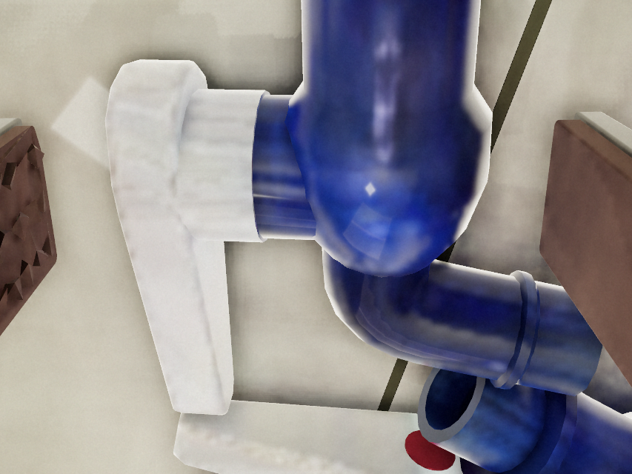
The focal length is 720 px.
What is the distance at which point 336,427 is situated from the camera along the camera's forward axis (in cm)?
13.7

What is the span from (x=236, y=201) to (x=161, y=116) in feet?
0.047

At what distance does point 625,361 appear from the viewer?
0.237 ft

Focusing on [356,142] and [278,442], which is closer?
[356,142]

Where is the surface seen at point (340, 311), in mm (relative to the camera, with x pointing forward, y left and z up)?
(109, -4, -11)

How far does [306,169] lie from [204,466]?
6.7 cm

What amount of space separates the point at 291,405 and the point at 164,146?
66mm

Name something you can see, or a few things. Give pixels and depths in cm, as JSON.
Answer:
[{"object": "blue tap", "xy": [313, 167], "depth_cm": 9.0}]

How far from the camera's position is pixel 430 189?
88mm

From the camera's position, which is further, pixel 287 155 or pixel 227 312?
pixel 227 312

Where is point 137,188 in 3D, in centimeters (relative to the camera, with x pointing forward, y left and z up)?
(9.4, 2.3, 0.6)

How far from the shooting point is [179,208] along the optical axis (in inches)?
3.76

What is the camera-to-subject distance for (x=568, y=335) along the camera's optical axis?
10.6 cm

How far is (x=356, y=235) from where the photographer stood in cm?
9.2

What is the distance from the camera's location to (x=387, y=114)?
0.085 metres

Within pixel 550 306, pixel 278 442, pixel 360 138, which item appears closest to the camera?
pixel 360 138

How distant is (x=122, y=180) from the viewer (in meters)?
0.094

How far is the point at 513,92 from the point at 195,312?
0.193ft
